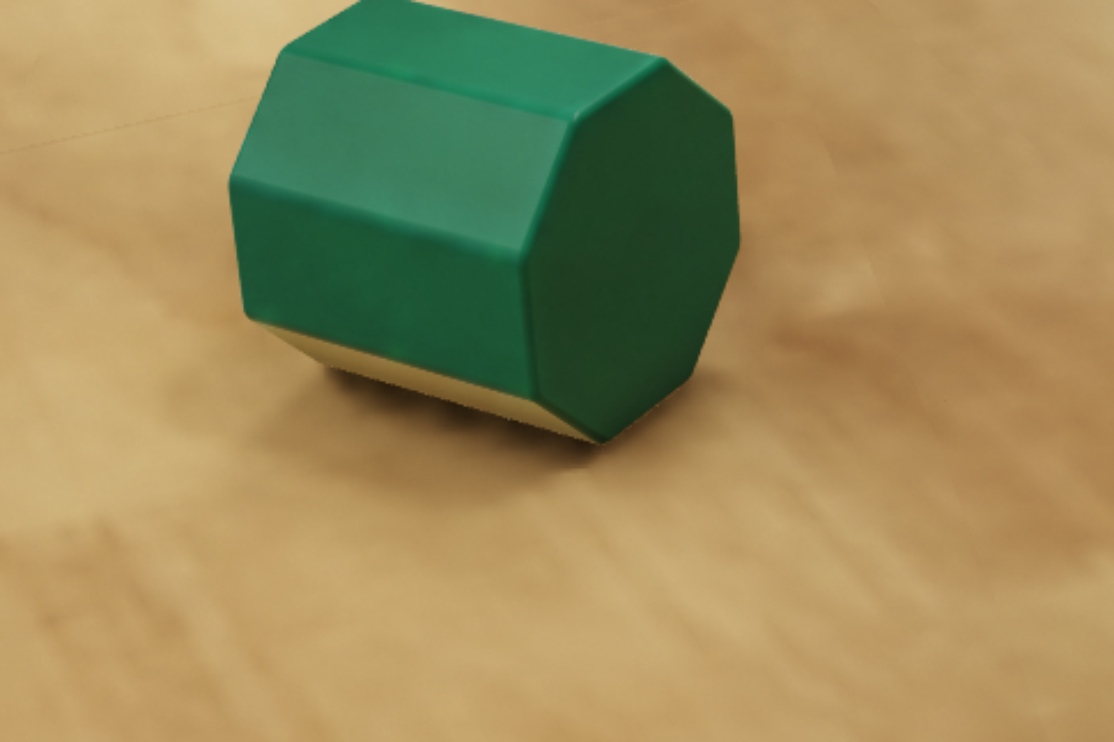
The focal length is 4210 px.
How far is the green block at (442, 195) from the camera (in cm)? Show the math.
Real span ≈ 5.2 cm
Edge pixels: (245, 137), (727, 279)
Apparent span = √((727 - 245)² + (279 - 137)²) = 502 px
Distance = focal length · real span / apparent span = 4210 · 5.2 / 502 = 43.6 cm
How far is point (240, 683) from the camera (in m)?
0.392
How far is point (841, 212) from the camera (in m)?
0.468
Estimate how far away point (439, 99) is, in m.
0.418
